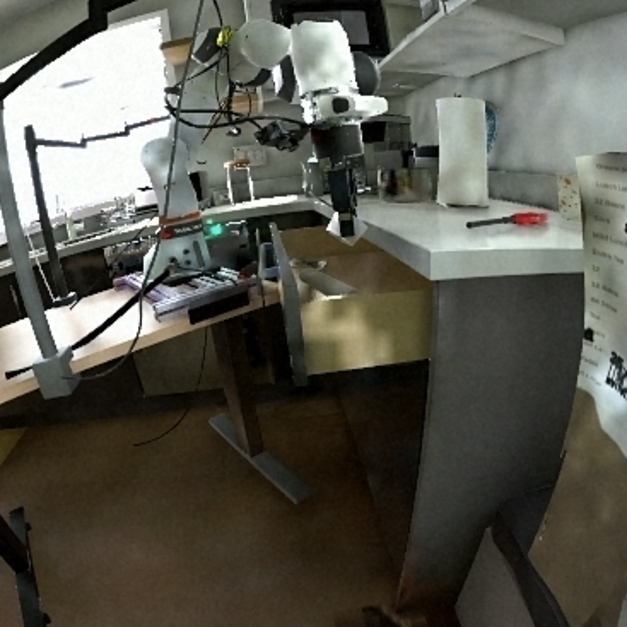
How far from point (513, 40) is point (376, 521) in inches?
59.10

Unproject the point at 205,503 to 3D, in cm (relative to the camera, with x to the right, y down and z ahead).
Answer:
(-37.9, 66.5, 121.9)

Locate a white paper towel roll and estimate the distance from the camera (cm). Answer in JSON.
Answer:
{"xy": [457, 151], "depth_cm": 87.0}

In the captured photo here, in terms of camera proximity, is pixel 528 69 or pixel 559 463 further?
pixel 528 69

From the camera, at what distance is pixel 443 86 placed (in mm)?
1491

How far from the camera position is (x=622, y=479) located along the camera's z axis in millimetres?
290

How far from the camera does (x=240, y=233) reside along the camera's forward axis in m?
1.494

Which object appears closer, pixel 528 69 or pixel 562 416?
pixel 562 416

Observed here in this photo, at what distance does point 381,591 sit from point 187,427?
1155 millimetres

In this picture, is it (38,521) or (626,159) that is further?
(38,521)

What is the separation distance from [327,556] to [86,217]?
82.88 inches

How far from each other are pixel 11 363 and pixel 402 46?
1.358 metres

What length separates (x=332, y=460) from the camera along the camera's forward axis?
4.598ft

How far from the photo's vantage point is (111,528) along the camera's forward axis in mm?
1089

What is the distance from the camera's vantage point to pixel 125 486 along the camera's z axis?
1.304m

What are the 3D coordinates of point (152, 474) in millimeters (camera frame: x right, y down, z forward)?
(-647, 634, 1372)

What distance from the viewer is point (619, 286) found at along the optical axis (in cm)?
29.7

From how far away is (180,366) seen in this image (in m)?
1.662
